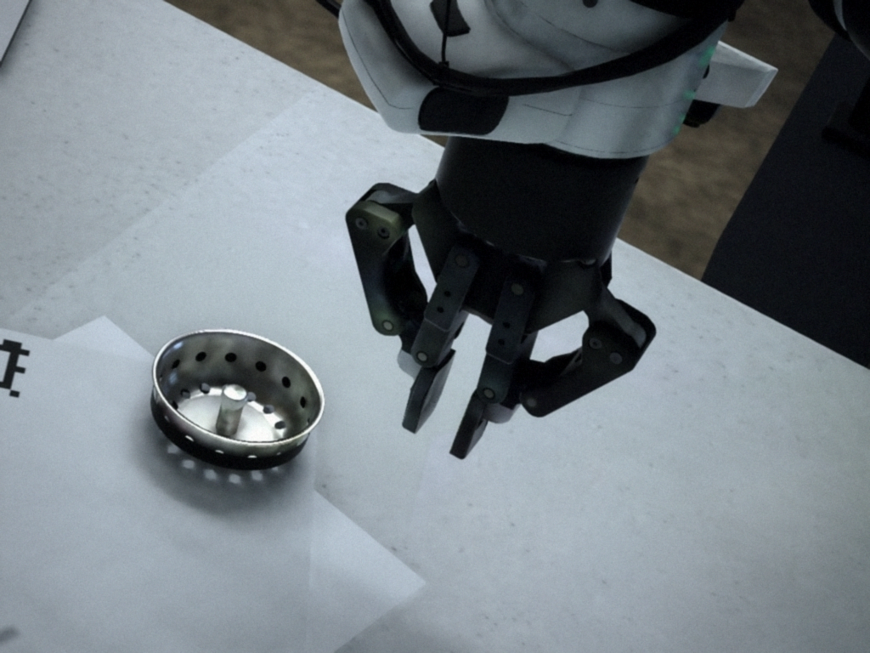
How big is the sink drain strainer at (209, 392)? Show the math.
Physical size ≈ 7.8 cm
Edge pixels: (152, 376), (317, 423)
Size in pixels = √((317 - 152)² + (423 - 376)²) = 172 px
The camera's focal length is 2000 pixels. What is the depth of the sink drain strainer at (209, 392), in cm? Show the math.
Distance = focal length · physical size / size in pixels = 2000 · 7.8 / 172 = 90.7 cm
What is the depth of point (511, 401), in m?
0.821
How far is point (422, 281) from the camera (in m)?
1.090
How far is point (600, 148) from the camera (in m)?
0.707
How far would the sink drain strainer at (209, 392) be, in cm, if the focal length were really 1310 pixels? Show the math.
Distance = focal length · physical size / size in pixels = 1310 · 7.8 / 172 = 59.4 cm
